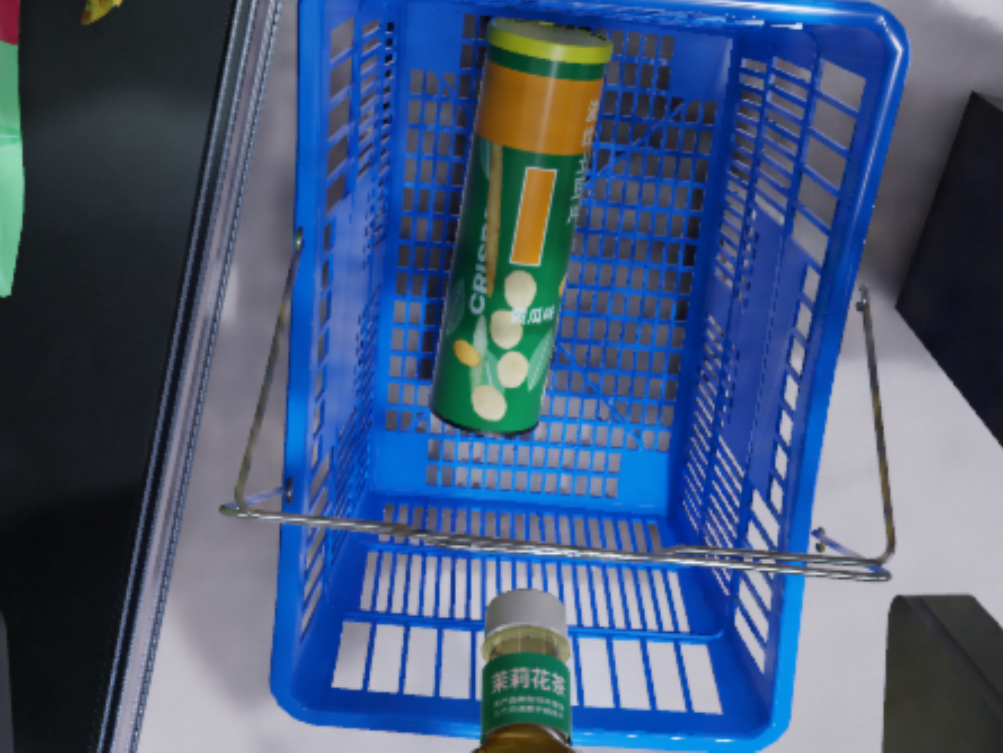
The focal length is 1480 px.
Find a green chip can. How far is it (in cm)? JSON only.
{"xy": [494, 289], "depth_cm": 83.6}
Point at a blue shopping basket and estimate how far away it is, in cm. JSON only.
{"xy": [756, 384], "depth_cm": 81.1}
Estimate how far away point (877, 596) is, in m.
0.982
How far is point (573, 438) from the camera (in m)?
0.948
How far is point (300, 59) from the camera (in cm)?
67.3
